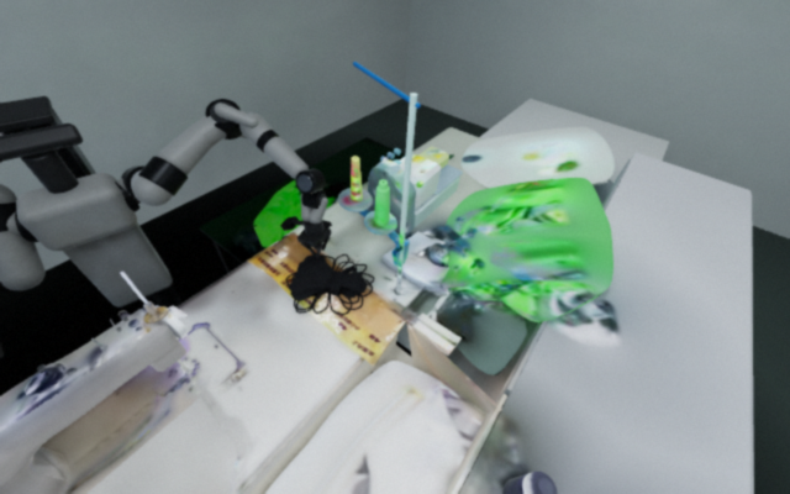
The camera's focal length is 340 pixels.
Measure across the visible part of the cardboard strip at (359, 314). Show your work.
True size ≈ 18.2 cm
Edge pixels: (340, 338), (377, 294)
Apparent size = √((377 - 340)² + (338 - 294)²) = 57 px
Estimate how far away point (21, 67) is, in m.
1.524
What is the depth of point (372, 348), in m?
0.932
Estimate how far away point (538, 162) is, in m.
1.662
